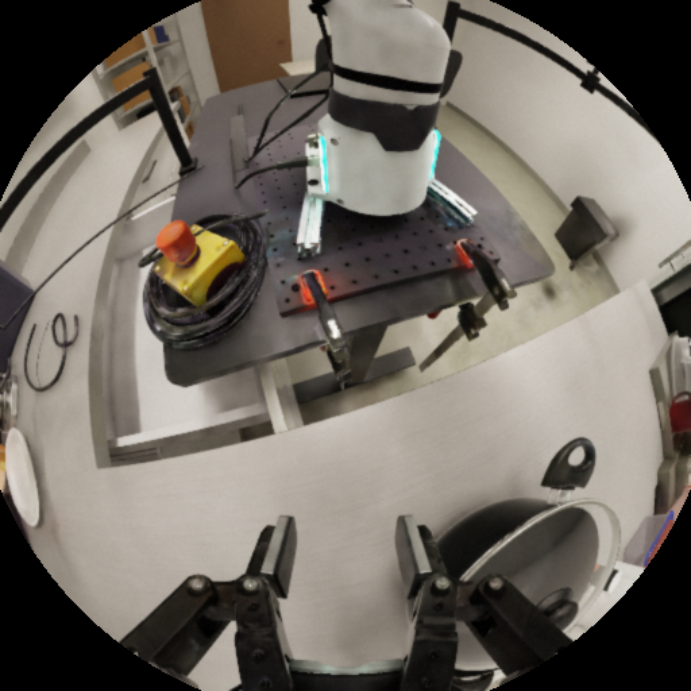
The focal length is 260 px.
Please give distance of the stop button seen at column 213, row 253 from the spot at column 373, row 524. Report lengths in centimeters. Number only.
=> 34.2
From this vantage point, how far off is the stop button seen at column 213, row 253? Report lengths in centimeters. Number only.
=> 22.9
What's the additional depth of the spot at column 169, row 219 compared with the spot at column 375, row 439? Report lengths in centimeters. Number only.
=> 27.1
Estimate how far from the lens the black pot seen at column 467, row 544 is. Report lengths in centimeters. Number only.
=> 17.3
